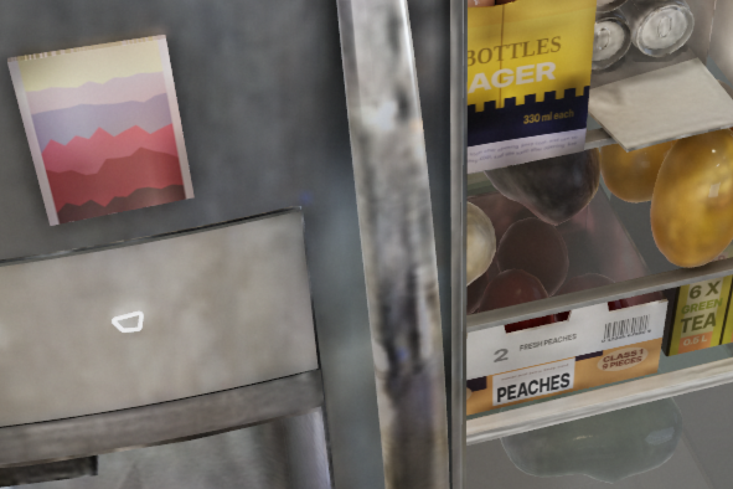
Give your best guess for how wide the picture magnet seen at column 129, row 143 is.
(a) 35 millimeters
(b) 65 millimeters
b
